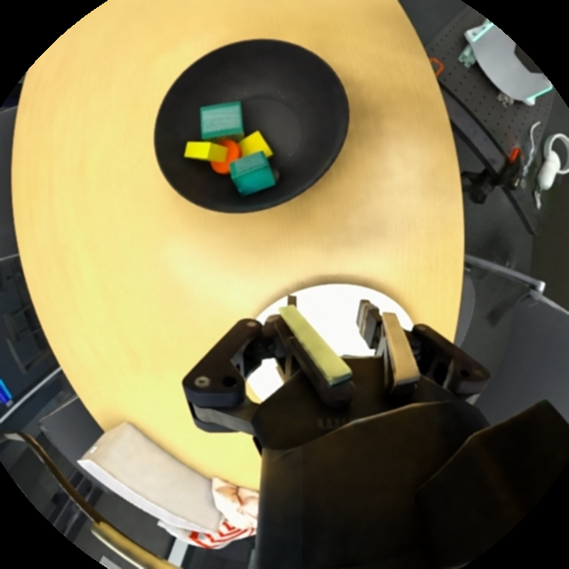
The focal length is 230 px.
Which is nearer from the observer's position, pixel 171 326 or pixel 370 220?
pixel 370 220

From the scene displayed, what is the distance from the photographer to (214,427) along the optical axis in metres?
0.078

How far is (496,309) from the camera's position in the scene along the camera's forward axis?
47.79 inches

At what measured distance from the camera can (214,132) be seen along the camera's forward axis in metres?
0.181

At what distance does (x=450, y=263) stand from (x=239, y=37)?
387mm

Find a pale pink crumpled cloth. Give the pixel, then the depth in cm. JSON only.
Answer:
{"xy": [226, 495], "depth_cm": 41.7}

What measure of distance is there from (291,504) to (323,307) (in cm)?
22.3

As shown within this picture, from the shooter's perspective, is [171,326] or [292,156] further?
[171,326]

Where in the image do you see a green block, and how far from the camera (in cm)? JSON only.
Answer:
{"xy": [214, 128], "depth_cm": 18.0}

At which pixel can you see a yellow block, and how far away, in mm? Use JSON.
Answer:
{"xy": [216, 155], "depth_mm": 187}

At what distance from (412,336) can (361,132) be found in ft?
0.679

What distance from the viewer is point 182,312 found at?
0.288m

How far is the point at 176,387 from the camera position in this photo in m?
0.339

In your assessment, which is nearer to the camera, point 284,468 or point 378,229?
point 284,468

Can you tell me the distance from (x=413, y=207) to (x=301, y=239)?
13.2 cm

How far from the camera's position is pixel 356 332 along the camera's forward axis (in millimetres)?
268

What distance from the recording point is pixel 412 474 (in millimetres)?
26

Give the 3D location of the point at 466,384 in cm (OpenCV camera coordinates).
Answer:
(8.1, 4.5, 7.3)

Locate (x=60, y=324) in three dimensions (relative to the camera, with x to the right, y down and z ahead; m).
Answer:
(-0.521, 0.094, 0.348)

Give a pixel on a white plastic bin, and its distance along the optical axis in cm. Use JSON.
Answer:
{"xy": [178, 492], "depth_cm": 36.9}

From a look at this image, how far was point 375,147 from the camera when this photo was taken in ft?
0.660
